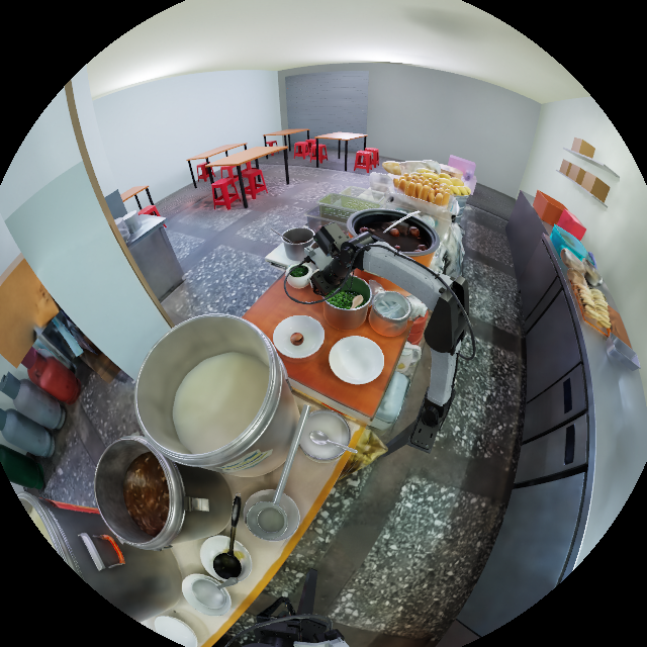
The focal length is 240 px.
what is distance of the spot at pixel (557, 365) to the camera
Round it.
around 96 cm

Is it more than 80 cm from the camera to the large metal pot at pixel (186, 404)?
no

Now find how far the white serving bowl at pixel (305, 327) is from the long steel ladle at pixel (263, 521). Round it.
around 68 cm

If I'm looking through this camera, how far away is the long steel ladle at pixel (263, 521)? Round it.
around 56 cm

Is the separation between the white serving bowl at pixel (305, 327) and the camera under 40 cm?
no

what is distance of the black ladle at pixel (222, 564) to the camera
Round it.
around 44 cm

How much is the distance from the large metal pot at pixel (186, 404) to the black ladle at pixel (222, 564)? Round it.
around 55 cm

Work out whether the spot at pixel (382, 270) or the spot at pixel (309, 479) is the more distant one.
the spot at pixel (309, 479)

